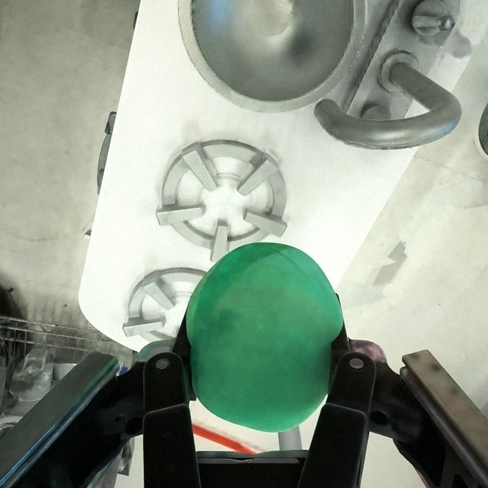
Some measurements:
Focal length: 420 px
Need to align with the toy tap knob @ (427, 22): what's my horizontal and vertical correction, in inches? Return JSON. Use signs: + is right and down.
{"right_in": 4.7, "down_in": -4.5}

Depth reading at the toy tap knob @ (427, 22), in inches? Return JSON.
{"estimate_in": 13.2}

